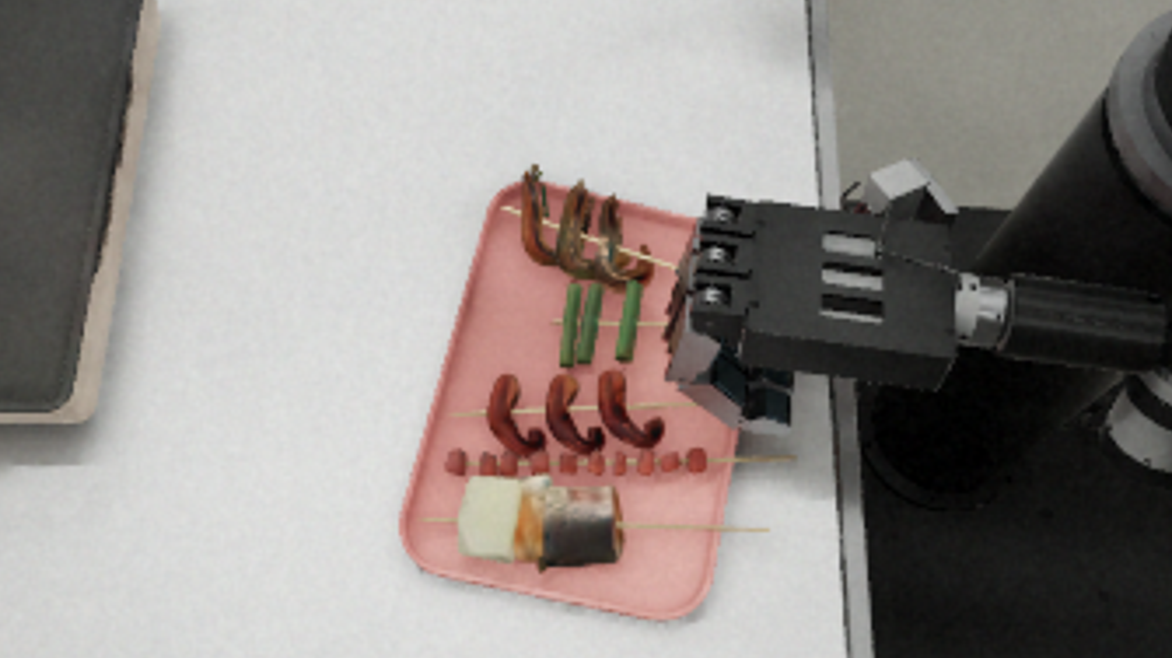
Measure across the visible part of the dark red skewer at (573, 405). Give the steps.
Physical size ≈ 5.5 cm
Opposite edges: (571, 374), (576, 451)
Size in the image = √((576 - 571)² + (451 - 374)²) = 77 px
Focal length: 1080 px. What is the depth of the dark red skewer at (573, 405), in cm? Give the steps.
Distance = focal length × physical size / size in the image = 1080 × 5.5 / 77 = 77.1 cm
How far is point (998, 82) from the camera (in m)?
1.858
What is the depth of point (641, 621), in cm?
72.0
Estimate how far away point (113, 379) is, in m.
0.737
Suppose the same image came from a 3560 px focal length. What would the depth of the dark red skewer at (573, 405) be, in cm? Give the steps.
Distance = focal length × physical size / size in the image = 3560 × 5.5 / 77 = 254.3 cm
